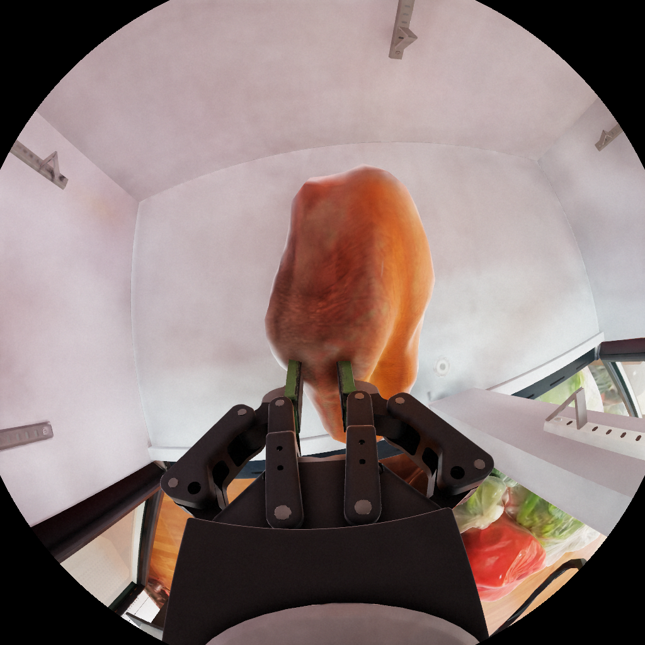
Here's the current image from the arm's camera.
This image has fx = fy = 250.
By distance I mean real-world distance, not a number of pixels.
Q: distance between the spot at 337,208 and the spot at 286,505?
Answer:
151 millimetres.
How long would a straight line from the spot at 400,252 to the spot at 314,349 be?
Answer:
77 millimetres.
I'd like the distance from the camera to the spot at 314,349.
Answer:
143 millimetres.
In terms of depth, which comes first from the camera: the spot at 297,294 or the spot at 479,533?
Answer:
The spot at 297,294.
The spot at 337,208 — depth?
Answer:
140 millimetres.
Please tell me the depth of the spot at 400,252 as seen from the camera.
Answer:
137 millimetres.
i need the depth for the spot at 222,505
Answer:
75 millimetres.
